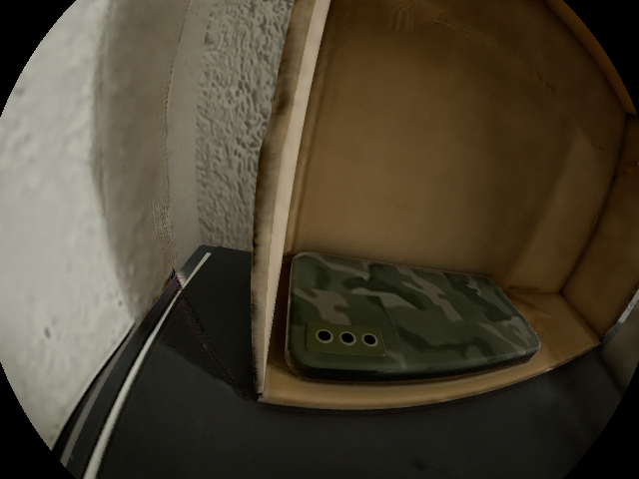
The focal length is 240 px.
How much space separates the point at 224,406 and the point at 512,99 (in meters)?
0.205

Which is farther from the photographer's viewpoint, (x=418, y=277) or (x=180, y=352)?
(x=418, y=277)

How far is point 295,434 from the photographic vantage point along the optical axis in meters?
0.061

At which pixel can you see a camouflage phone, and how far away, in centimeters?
(387, 335), 8.9 centimeters

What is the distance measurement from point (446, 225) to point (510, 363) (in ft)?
0.301

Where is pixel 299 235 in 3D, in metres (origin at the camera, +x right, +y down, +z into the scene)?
(-0.012, -0.003, 0.132)

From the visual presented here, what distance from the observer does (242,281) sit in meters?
0.128

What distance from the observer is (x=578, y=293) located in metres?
0.140

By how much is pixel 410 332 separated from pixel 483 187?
0.316 feet

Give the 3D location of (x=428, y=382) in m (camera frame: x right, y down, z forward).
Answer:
(0.047, 0.062, 0.081)

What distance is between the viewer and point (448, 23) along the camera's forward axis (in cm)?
7.0

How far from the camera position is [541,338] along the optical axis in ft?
0.345

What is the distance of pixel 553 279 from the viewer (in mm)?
158

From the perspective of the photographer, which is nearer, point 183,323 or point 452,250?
point 183,323

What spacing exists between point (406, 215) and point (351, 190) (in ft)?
0.115

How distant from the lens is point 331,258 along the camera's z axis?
0.443ft

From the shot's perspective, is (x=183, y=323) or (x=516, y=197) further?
(x=516, y=197)

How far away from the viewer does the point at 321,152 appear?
10.9 centimetres
